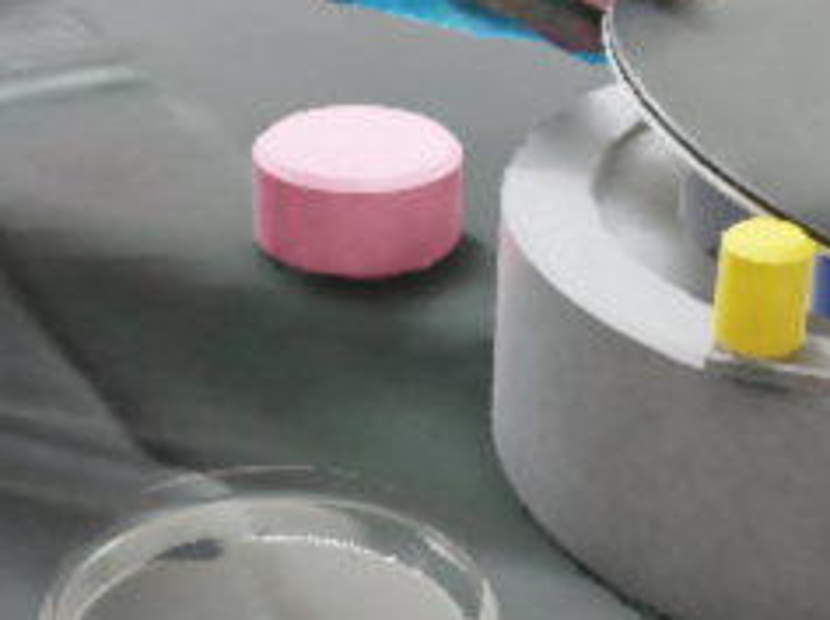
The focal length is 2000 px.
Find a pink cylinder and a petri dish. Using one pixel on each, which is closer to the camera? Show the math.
Pink cylinder: at (400, 194), depth ≈ 57.0 cm
Petri dish: at (334, 558), depth ≈ 45.4 cm
Compare the depths: 45.4 < 57.0
Answer: petri dish
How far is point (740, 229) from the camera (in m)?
0.39
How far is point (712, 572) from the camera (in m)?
0.42
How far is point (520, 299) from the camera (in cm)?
45.9
